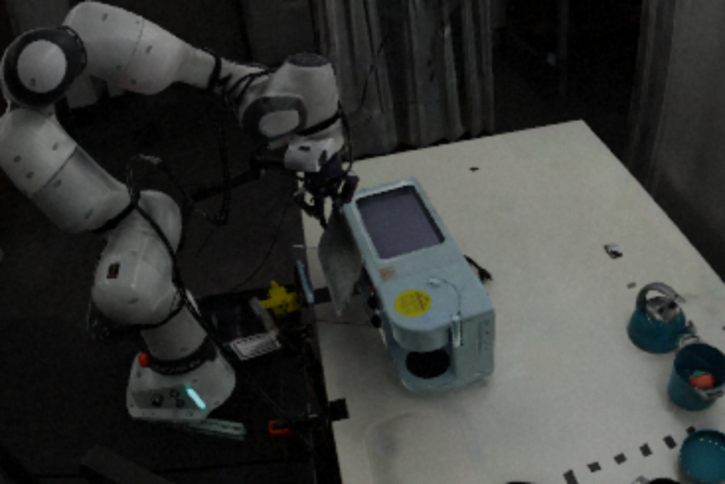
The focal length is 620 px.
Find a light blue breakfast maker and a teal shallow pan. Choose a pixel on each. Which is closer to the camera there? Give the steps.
Light blue breakfast maker: pixel (439, 354), depth ≈ 116.7 cm
Teal shallow pan: pixel (702, 463), depth ≈ 94.0 cm
Depths: 94.0 < 116.7
Closer: teal shallow pan
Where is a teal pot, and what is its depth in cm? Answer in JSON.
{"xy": [700, 350], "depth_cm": 108.2}
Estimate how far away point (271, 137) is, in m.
1.002
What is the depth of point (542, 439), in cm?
103.2
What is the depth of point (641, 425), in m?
1.029
